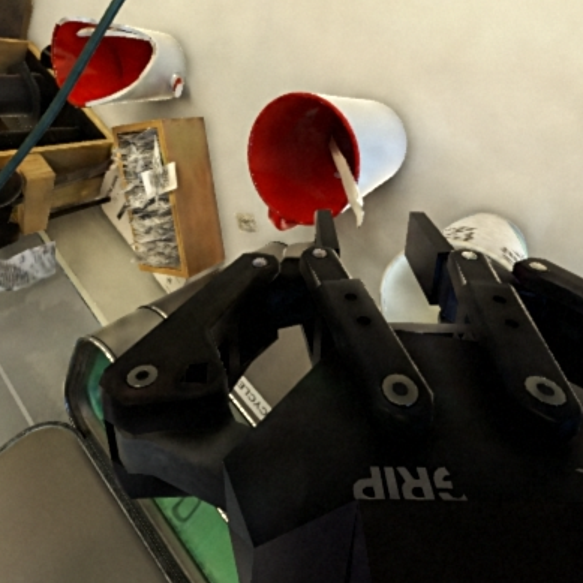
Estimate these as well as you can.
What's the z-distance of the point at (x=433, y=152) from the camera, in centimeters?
Its depth is about 29.8 centimeters.
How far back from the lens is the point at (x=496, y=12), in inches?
Around 9.0 inches.
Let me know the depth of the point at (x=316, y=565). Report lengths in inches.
It's about 1.9 inches away.
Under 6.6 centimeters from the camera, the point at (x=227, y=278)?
No.
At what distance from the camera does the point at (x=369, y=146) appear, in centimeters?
Depth: 23.4 centimeters.
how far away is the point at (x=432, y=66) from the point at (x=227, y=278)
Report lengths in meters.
About 0.268 meters, straight-line.
